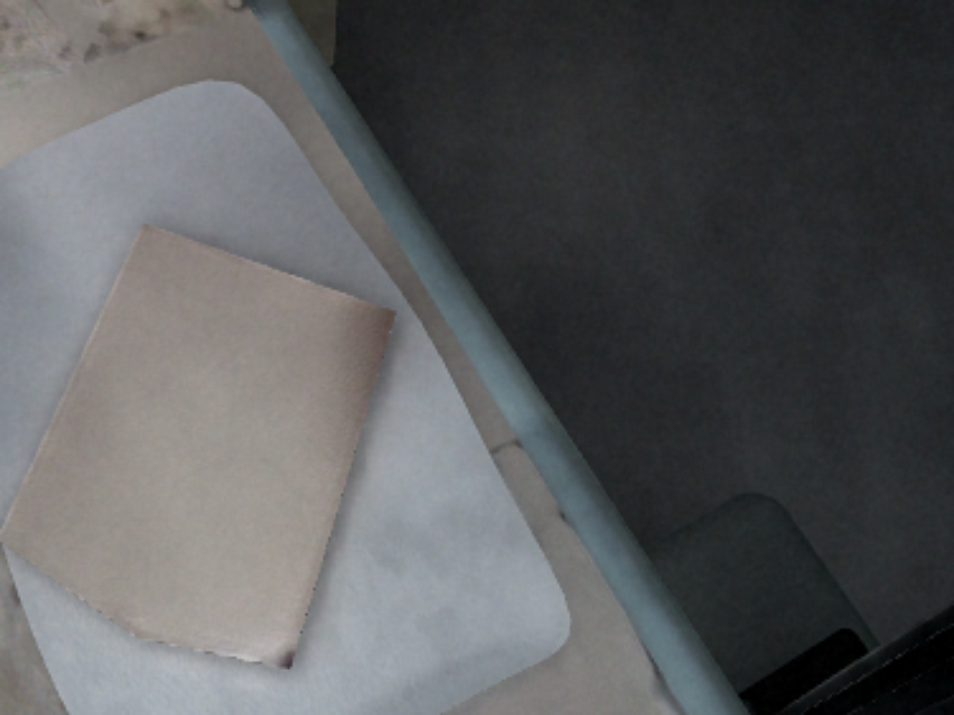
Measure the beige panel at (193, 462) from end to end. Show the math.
Physical span ≈ 18.3 cm
Edge pixels: (132, 636), (263, 264)
Span in pixels = sqrt((263 - 132)^2 + (636 - 264)^2) = 394 px
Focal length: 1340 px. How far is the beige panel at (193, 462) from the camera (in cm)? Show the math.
Distance from the camera = focal length * physical span / span in pixels = 1340 * 18.3 / 394 = 62.2 cm
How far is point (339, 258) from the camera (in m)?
0.663
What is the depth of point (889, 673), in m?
0.843
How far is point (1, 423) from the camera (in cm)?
60.0
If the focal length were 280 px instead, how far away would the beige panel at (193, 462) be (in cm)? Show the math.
Distance from the camera = focal length * physical span / span in pixels = 280 * 18.3 / 394 = 13.0 cm
